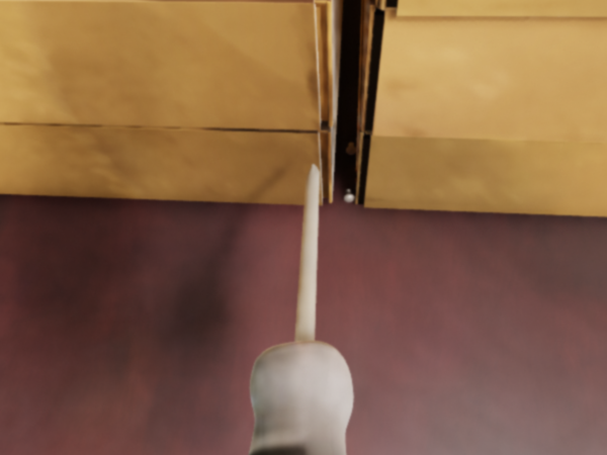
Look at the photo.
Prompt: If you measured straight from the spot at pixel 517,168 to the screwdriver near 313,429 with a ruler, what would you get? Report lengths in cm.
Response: approximately 16.2 centimetres

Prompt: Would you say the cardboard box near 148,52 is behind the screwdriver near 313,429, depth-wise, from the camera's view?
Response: yes

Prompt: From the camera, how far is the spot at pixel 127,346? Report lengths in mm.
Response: approximately 239 millimetres

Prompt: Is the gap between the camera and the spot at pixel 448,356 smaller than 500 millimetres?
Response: yes

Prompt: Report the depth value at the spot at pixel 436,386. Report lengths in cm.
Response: approximately 22.4 centimetres

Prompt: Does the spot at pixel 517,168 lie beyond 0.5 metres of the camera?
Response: no

